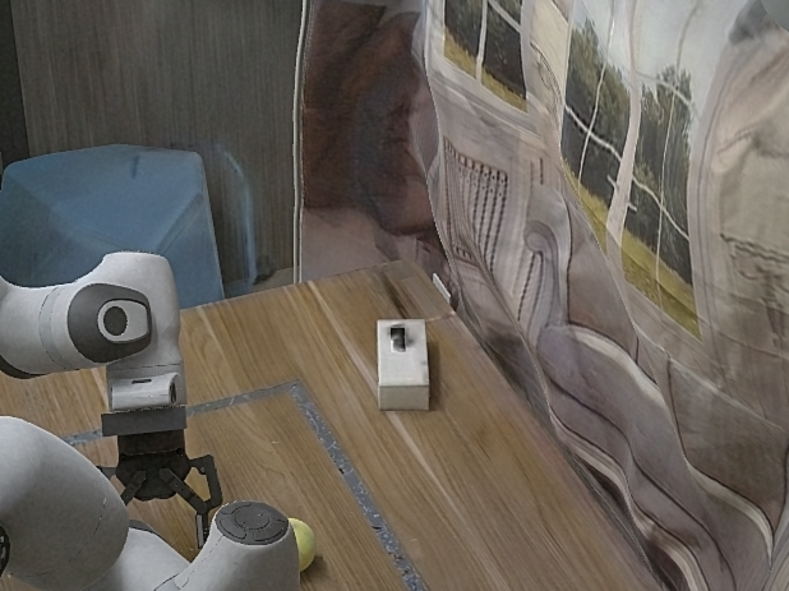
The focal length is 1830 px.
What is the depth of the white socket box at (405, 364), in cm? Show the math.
Real size ≈ 6.6 cm
Edge pixels: (378, 365), (427, 364)
Apparent size = √((427 − 378)² + (365 − 364)²) = 49 px
Distance from the camera = focal length × real size / apparent size = 1830 × 6.6 / 49 = 246.5 cm
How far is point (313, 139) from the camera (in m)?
2.761
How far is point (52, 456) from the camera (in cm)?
143.4
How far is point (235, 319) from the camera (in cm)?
259.2
